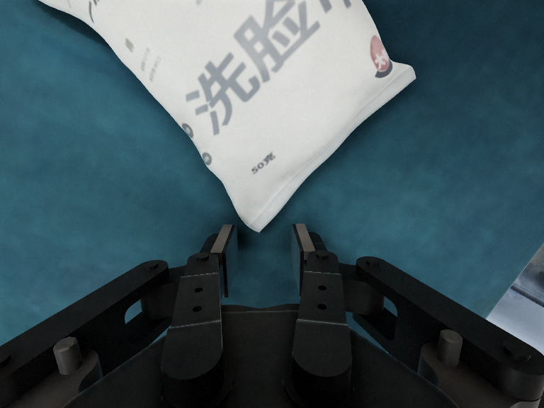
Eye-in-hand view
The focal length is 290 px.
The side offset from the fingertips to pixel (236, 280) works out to 1.6 centimetres left.
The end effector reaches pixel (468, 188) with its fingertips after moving 11.4 centimetres right, 2.8 centimetres up and 1.3 centimetres forward.
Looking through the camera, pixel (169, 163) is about 15.4 centimetres away.
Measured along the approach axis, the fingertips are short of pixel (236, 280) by 0.8 centimetres.
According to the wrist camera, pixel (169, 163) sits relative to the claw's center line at 4.2 centimetres up.
